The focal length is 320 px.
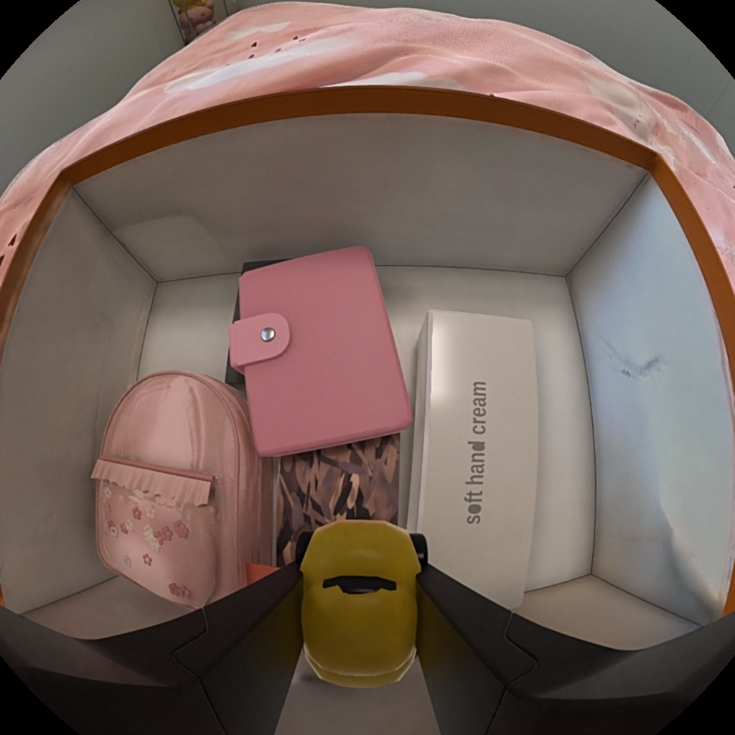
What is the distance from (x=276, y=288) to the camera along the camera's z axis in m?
0.145

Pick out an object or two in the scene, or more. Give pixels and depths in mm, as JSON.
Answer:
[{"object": "yellow toy", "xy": [354, 646], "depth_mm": 49}, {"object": "pink card holder", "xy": [311, 385], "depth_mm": 132}, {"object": "white long carton", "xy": [486, 524], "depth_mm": 119}]

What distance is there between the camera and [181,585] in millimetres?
93

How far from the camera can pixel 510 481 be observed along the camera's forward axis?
124mm

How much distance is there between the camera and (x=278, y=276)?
147 millimetres

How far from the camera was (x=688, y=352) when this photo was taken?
86 millimetres

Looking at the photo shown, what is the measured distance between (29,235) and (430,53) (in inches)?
16.04

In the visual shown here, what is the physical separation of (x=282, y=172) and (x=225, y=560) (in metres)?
0.163

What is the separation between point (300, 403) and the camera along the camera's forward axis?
0.130 metres

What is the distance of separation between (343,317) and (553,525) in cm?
15.9

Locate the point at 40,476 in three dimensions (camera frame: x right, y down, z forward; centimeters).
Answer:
(-14.7, 4.9, 8.4)

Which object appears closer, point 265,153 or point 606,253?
point 265,153

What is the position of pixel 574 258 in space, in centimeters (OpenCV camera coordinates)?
(13.1, -6.9, 16.7)

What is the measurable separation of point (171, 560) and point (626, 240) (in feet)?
0.846

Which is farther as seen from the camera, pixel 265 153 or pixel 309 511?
pixel 309 511

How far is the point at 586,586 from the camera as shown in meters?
0.121

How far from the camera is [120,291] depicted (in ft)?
0.495

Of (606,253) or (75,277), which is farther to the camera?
(606,253)
